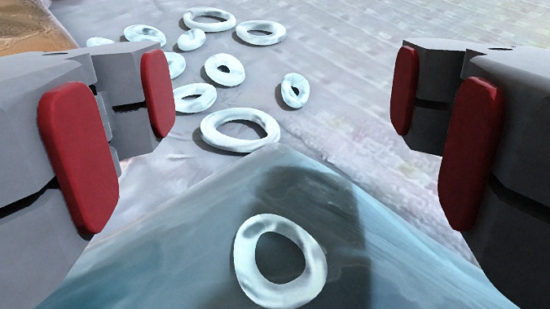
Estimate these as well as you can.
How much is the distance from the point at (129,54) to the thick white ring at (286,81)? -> Approx. 14.4 centimetres
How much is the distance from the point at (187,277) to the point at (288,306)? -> Approx. 4.0 centimetres
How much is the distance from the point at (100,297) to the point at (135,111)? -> Approx. 6.7 centimetres
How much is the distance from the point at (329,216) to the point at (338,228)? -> Approx. 0.8 centimetres
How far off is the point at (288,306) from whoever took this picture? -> Approx. 10.4 centimetres
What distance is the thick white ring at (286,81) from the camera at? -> Approx. 23.5 centimetres
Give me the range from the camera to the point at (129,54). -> Approx. 10.4 centimetres
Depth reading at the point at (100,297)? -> Approx. 11.5 centimetres
